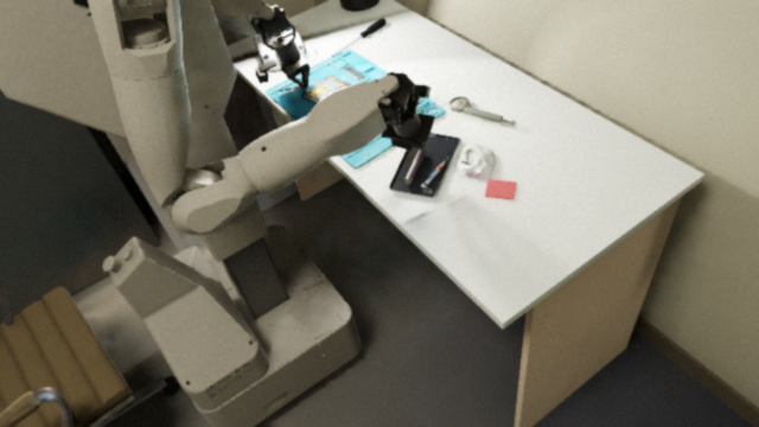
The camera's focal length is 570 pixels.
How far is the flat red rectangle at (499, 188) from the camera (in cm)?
125.8
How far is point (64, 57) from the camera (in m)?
0.974
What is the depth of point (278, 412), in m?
1.765
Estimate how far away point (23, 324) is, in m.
1.587
